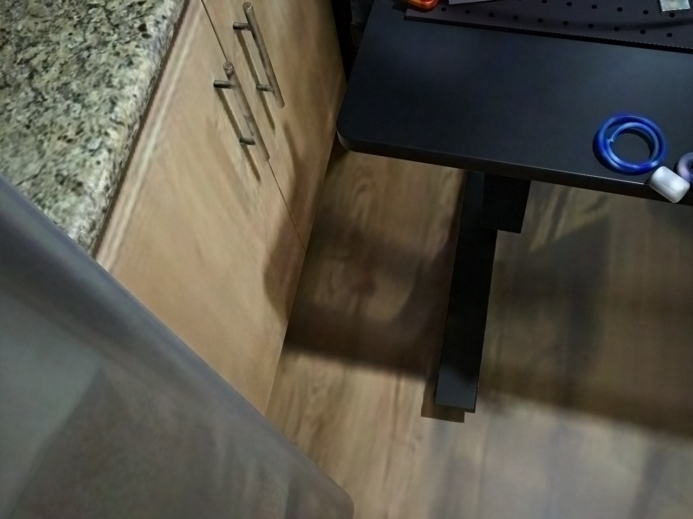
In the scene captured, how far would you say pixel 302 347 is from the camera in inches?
59.62

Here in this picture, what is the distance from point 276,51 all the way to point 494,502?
34.69 inches

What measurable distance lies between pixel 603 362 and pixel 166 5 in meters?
1.083

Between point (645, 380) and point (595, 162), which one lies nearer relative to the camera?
point (595, 162)

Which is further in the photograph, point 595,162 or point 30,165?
point 595,162

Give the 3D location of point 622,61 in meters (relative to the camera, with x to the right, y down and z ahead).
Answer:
(0.277, -0.199, 0.741)

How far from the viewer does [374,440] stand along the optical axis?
142.1 cm

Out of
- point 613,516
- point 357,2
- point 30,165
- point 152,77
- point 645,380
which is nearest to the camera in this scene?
point 30,165

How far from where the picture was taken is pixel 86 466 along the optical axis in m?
0.363

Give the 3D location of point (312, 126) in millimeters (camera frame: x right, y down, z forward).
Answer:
(-64, -252, 1394)

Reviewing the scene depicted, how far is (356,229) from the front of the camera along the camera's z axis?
1609mm

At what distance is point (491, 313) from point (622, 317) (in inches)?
10.04

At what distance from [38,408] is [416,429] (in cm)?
116.6

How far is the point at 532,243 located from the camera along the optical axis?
1547 millimetres

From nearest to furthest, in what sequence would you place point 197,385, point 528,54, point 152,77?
1. point 197,385
2. point 152,77
3. point 528,54

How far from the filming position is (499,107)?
2.422 ft

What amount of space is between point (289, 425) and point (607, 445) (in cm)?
60.1

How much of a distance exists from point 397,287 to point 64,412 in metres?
1.229

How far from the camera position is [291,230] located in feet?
4.426

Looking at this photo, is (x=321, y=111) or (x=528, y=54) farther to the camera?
(x=321, y=111)

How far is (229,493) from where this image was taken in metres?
0.589

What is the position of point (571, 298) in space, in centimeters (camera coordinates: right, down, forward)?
(45.5, 7.8, 148.9)

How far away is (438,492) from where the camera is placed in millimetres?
1369
